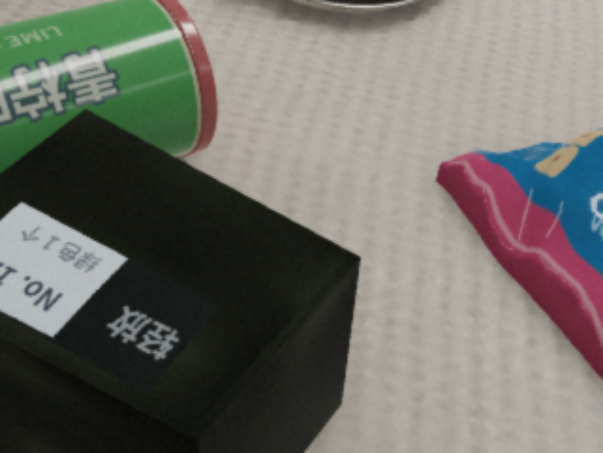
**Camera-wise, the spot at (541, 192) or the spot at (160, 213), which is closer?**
spot at (160, 213)

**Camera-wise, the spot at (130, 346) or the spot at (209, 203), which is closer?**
spot at (130, 346)

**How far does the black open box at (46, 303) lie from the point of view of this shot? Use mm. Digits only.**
279

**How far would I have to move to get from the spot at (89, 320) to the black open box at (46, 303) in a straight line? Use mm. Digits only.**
13

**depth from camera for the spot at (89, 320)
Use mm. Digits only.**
277

